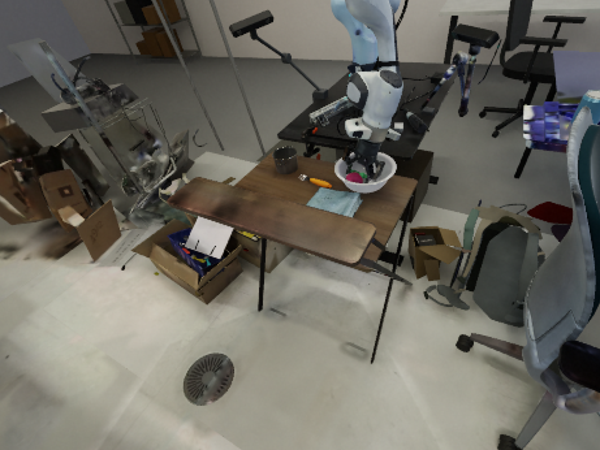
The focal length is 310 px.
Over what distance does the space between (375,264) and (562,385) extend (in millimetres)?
684

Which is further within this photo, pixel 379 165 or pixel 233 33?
pixel 233 33

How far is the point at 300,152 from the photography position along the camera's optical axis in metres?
2.678

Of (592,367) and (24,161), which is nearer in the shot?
(592,367)

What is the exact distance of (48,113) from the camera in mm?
1927

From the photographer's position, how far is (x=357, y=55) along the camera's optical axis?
4.178 ft

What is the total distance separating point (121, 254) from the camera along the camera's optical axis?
2098mm

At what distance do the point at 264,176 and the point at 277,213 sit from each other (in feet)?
1.377

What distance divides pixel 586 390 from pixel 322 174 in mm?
997

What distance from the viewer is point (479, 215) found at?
1.265 meters

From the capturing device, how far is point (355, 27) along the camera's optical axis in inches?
47.30

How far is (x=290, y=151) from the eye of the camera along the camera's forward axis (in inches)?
49.03

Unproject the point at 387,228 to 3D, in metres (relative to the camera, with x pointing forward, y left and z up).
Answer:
(0.920, -0.272, -0.012)

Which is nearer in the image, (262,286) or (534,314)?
(534,314)

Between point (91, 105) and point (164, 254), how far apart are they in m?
0.892

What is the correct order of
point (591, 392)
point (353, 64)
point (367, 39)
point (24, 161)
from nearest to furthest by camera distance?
1. point (591, 392)
2. point (367, 39)
3. point (353, 64)
4. point (24, 161)

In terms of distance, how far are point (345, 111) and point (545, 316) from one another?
1.128 meters

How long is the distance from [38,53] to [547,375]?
8.894 feet

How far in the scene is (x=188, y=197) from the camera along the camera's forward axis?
976 millimetres

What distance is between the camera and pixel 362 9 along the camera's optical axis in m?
0.839

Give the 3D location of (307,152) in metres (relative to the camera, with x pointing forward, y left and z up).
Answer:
(1.346, -0.044, 0.304)

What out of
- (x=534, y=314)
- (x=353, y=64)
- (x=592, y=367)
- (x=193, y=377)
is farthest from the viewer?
(x=193, y=377)

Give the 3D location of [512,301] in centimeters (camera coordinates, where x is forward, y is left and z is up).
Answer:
(128.4, -96.4, -34.5)
